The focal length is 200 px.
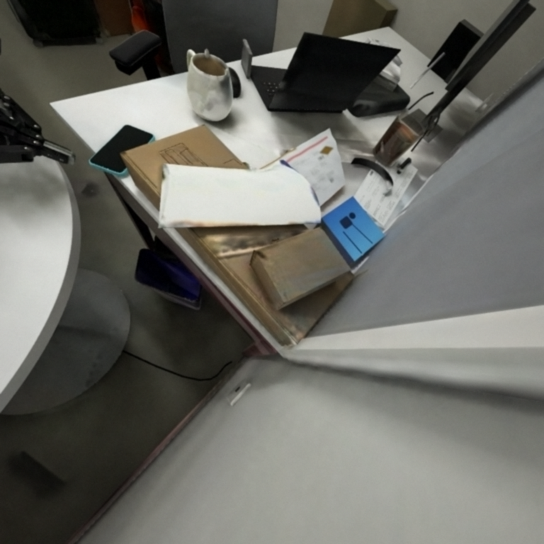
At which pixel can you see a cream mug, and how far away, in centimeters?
[217, 98], 49.0 centimeters

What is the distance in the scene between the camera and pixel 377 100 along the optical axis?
74.8 cm

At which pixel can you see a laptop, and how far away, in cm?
(321, 80), 55.4 cm

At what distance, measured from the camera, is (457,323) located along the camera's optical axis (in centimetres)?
10.9

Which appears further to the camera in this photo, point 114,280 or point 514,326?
point 114,280

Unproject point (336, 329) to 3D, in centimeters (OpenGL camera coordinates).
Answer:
(8.1, -7.1, -24.9)

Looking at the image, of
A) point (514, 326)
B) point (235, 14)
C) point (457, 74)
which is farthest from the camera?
point (235, 14)

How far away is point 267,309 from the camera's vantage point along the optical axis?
0.316 m

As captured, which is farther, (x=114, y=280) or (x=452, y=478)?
(x=114, y=280)

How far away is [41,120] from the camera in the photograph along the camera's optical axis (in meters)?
1.232

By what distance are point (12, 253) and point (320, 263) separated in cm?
49.9

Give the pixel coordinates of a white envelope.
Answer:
(215,197)

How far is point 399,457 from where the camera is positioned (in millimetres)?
129

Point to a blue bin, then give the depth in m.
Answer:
(164,276), 0.983 m

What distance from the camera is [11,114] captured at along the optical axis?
32.3cm

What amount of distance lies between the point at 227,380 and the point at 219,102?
3.254ft

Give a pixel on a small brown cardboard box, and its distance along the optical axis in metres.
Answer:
[293, 263], 0.299 metres

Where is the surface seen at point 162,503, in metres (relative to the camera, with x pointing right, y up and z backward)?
(-0.200, -0.424, -0.364)

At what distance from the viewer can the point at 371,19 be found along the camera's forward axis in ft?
3.975

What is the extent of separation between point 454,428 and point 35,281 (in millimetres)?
532

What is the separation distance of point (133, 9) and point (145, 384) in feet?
6.947

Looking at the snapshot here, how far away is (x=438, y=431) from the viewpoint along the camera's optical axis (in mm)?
123
